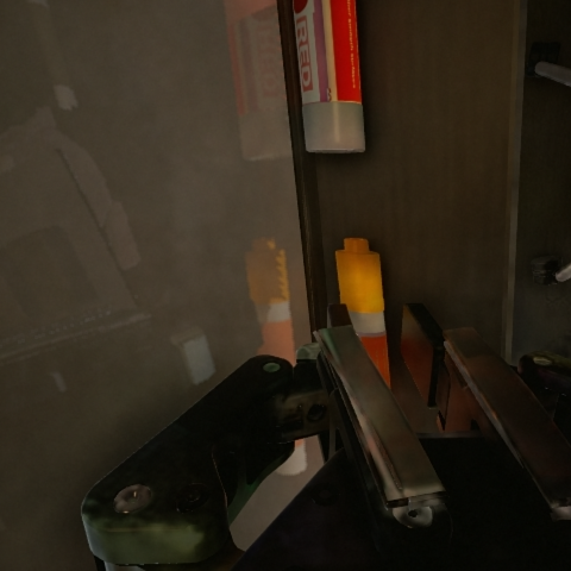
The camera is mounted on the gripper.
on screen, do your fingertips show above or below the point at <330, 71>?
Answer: Below
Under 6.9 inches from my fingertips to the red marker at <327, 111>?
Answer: Yes
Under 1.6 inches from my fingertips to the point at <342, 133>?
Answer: No
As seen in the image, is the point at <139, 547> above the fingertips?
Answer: No
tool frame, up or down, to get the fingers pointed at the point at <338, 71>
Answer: Up
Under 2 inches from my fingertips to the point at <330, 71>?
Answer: No
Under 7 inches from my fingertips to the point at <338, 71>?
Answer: Yes
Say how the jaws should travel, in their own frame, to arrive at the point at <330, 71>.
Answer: Left: 0.7 inches / up: 3.6 inches / forward: 0.7 inches
